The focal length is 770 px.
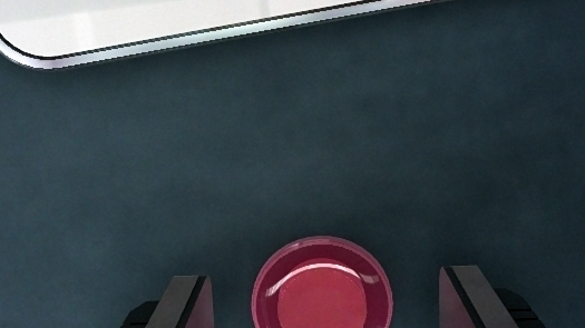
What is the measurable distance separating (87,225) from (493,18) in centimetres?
9.6

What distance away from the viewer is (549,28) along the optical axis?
15.6 cm

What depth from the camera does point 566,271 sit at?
0.547 feet

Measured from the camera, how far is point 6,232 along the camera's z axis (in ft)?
0.551

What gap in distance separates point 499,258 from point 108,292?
0.086 metres

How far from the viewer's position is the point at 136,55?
0.150 m

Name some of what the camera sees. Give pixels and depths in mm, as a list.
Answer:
- pink whiteboard magnet (317, 275): 161 mm

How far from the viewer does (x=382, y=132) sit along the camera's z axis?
0.161 m

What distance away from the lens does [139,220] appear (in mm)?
167

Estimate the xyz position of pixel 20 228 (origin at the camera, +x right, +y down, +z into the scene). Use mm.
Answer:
(-58, 14, 168)

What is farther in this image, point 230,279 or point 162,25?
point 230,279

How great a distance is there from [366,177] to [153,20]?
0.054 metres

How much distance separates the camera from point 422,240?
0.544 ft

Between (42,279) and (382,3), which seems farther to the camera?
(42,279)

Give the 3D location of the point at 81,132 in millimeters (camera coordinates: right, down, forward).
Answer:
(-44, -7, 163)

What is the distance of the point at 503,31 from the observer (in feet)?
0.513
